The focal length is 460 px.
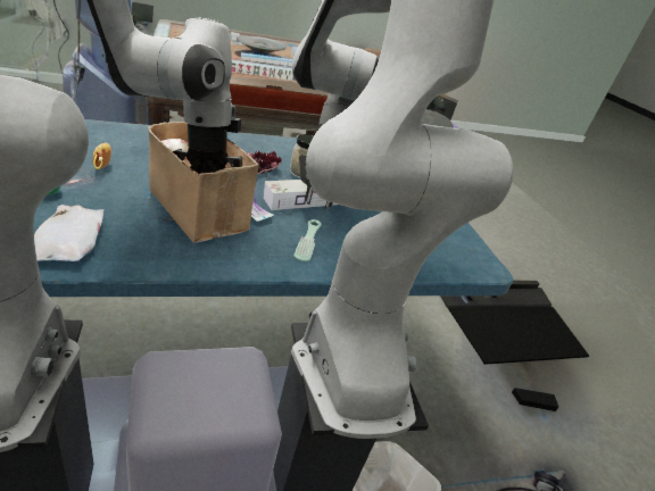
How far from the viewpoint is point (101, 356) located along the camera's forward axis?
1530 mm

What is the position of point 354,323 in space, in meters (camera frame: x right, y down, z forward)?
(0.037, 0.109, 0.648)

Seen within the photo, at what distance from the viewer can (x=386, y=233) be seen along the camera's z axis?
0.612 meters

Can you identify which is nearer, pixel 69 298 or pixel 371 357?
pixel 371 357

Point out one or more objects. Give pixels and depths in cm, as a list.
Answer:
- mahjong tiles (287,71): 196.8 cm
- cardboard box (214,209): 89.0 cm
- light green brush (306,247): 97.5 cm

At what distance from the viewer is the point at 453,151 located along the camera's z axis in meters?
0.534

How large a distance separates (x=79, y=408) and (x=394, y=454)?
80.7 centimetres

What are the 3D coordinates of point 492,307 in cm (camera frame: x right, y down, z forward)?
(77.2, 29.1, 222.2)

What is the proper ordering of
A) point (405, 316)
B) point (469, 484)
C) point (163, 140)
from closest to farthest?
point (163, 140)
point (469, 484)
point (405, 316)

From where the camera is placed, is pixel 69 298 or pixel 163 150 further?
pixel 69 298

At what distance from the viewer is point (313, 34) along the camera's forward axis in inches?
33.18

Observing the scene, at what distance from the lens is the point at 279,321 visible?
6.088ft

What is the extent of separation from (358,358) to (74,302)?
1.459m

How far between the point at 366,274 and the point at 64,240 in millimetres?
550

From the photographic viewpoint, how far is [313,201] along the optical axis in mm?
1124

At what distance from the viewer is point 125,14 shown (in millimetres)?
697

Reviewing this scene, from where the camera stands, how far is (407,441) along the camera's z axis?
1532 mm

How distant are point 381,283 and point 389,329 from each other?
0.086 meters
